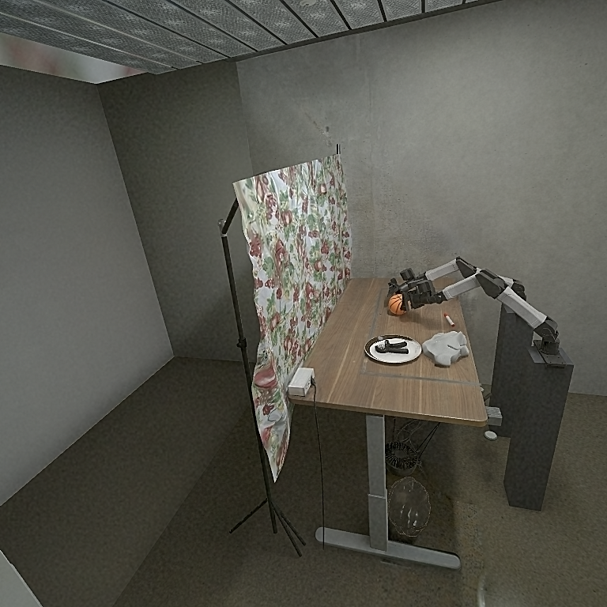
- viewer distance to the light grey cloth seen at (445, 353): 149cm.
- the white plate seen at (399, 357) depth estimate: 158cm.
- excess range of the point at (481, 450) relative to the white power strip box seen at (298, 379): 69cm.
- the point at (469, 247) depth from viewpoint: 235cm.
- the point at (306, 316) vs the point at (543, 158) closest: The point at (306, 316).
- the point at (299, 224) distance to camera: 154cm.
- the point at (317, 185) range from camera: 182cm.
